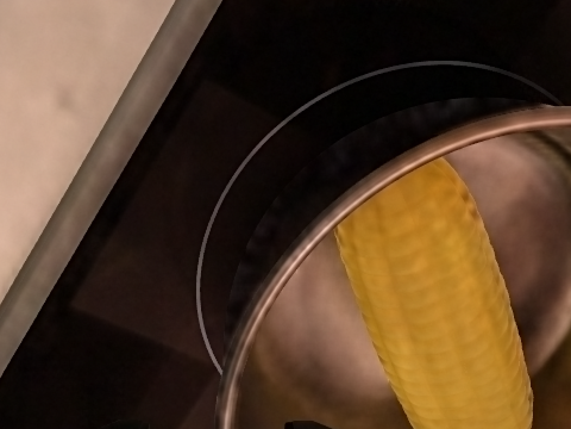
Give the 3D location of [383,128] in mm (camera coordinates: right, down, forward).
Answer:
(19, -17, 161)

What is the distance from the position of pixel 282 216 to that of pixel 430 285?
3.4 cm

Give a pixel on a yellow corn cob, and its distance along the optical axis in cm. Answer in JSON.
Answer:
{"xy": [426, 217], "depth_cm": 16.4}

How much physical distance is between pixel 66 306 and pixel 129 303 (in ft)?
0.048

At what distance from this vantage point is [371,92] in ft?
0.604

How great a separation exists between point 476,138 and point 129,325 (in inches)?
3.85

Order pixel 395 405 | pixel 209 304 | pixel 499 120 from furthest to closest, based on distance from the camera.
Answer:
pixel 395 405
pixel 209 304
pixel 499 120

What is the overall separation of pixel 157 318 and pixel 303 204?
0.198ft

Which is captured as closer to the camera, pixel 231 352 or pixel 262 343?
pixel 231 352

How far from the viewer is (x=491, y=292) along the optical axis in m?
0.176

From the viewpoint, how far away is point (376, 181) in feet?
0.446

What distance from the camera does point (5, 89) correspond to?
16.9 cm

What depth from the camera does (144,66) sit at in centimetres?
17.1

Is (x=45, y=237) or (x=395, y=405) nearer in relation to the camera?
(x=45, y=237)

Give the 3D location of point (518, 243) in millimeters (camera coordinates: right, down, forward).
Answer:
(58, 7, 209)

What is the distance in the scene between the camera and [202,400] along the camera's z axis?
20.9 cm

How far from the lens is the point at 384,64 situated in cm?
18.2

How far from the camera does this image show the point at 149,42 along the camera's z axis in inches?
6.77
